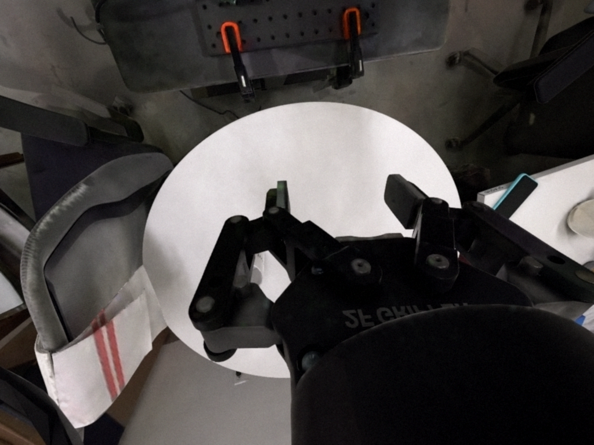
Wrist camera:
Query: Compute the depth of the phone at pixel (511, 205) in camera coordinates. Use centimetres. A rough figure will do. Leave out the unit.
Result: 65
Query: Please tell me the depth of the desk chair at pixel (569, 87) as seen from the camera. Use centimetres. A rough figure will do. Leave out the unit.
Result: 78
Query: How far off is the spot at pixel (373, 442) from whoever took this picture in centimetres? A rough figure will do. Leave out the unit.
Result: 3
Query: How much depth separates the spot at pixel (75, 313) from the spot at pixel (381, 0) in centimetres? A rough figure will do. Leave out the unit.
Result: 7
